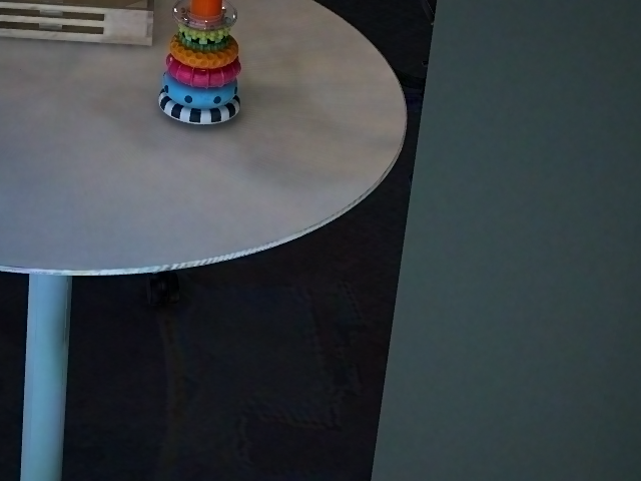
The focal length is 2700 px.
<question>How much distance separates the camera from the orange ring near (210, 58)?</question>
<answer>11.3 ft</answer>
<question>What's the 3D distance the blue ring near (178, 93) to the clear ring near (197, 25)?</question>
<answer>0.3 ft</answer>
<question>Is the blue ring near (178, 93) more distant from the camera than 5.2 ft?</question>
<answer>yes</answer>
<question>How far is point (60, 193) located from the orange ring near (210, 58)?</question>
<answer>0.9 ft</answer>
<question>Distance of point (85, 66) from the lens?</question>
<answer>11.9 ft</answer>
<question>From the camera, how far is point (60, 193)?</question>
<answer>10.9 ft</answer>
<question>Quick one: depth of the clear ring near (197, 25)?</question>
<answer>11.3 ft</answer>
